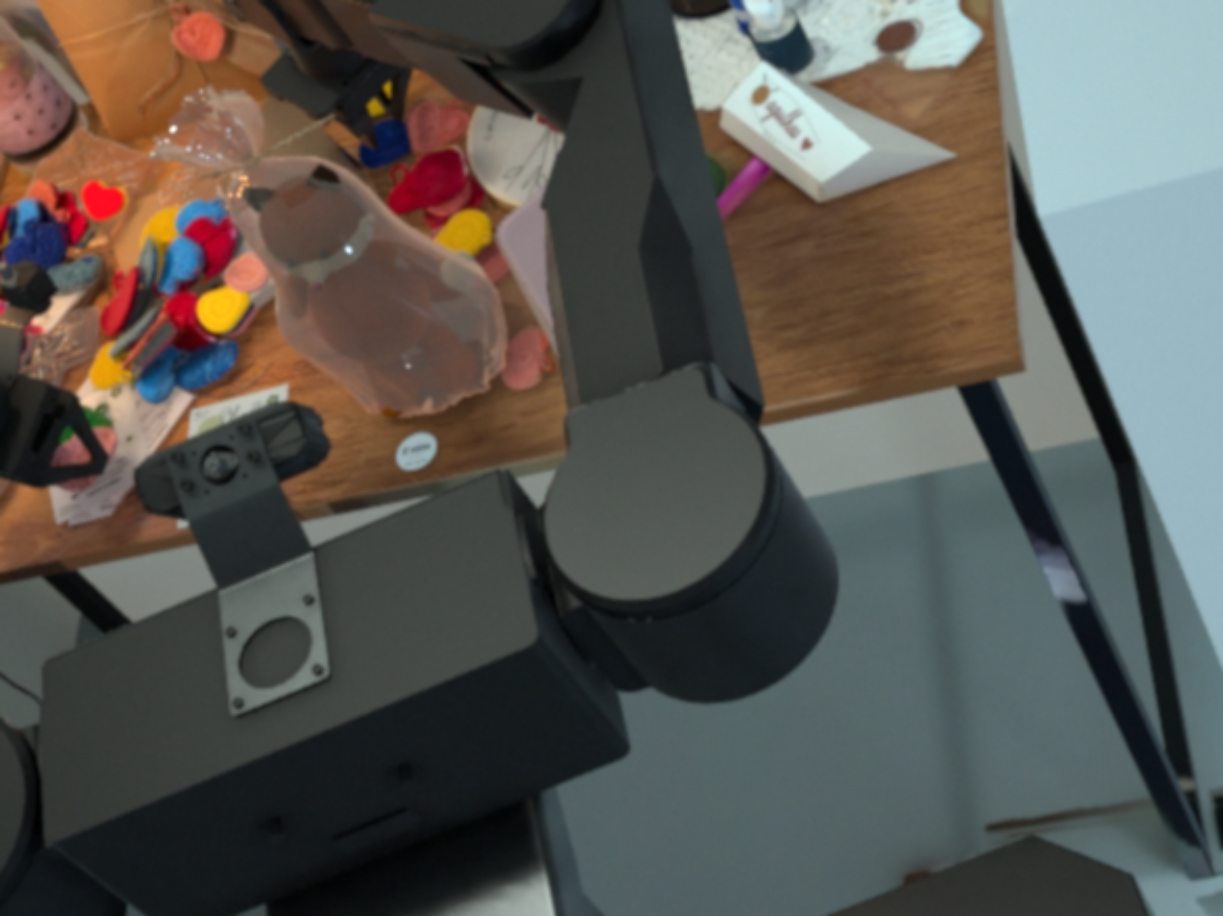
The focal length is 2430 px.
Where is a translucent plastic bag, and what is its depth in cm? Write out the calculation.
Position in the image: (372, 303)
Edge pixels: (183, 101), (472, 393)
Span in the image = √((472 − 183)² + (393 − 101)²) = 411 px
Real span ≈ 27.3 cm
Distance from the camera = focal length × real span ÷ span in the image = 2430 × 27.3 ÷ 411 = 161.4 cm
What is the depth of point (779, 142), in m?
1.622
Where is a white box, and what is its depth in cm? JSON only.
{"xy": [833, 153], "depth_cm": 160.4}
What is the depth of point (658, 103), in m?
1.338
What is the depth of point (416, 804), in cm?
120.0
